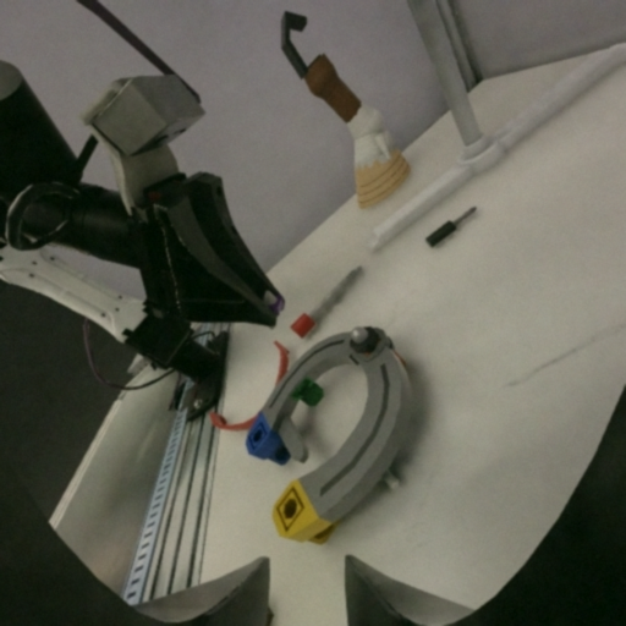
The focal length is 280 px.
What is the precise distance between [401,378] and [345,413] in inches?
3.59

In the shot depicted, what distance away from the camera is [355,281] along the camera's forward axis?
41.1 centimetres

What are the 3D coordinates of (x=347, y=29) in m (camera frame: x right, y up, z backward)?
(0.067, 0.545, -0.539)

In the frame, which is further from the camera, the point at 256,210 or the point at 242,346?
the point at 256,210

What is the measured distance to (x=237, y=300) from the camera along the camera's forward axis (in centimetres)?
23.0

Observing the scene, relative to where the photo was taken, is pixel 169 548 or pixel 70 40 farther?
pixel 70 40

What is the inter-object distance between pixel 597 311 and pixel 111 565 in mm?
584

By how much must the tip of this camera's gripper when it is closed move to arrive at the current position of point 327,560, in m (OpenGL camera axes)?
(0.011, -0.105, -0.115)

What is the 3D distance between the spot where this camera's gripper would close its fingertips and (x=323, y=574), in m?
0.158

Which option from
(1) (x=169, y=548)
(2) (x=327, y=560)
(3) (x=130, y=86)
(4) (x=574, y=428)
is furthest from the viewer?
(1) (x=169, y=548)

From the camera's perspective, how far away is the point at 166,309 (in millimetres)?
229

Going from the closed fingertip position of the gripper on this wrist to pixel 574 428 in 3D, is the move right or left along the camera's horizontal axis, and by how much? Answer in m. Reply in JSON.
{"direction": "right", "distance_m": 0.152}

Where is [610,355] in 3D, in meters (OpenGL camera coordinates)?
(0.182, -0.026, -0.172)

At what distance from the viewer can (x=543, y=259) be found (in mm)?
239

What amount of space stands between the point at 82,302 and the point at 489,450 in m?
0.518

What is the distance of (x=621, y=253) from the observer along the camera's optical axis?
0.203 metres

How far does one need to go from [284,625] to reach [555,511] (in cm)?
19.3

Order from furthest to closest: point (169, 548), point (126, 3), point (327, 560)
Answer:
point (126, 3) > point (169, 548) > point (327, 560)

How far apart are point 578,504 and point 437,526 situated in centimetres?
21.1

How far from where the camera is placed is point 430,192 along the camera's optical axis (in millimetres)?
391

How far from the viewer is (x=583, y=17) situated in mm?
382

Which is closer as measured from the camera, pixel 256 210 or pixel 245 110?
pixel 245 110

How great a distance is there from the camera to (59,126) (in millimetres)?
553

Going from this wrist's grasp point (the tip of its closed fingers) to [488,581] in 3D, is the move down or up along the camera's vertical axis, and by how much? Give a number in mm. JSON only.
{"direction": "down", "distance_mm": 66}

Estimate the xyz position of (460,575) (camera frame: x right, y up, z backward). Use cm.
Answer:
(8.2, -14.5, -15.5)

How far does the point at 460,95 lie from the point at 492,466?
385 mm

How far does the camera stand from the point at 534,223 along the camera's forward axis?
0.880 ft
